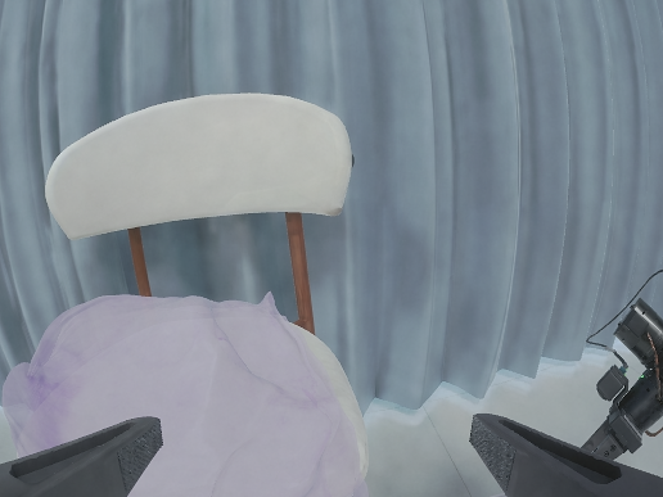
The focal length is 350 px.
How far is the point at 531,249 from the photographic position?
852mm

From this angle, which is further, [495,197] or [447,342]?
[447,342]

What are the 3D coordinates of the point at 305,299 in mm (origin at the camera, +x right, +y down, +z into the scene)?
(-48, 94, 626)

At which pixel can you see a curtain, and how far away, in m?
(509, 1), 0.673 m

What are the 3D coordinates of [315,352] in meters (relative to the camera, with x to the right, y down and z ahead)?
(-0.021, 0.141, 0.456)

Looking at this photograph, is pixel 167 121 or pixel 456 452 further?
pixel 456 452

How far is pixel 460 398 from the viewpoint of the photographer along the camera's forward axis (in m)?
0.918

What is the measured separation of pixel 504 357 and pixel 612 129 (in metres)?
0.769

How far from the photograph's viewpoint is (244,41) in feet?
1.869

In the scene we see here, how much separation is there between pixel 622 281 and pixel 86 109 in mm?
1580

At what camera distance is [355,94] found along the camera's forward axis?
2.079 ft

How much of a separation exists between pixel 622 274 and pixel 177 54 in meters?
1.413

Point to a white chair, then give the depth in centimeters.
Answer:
[212, 150], 53.5 centimeters

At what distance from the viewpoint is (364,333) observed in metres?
0.777

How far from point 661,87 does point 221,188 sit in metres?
1.414

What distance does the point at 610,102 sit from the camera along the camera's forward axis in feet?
2.316

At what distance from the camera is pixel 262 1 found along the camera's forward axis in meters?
0.583

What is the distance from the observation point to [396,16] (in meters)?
0.600

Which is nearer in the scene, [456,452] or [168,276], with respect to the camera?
[168,276]
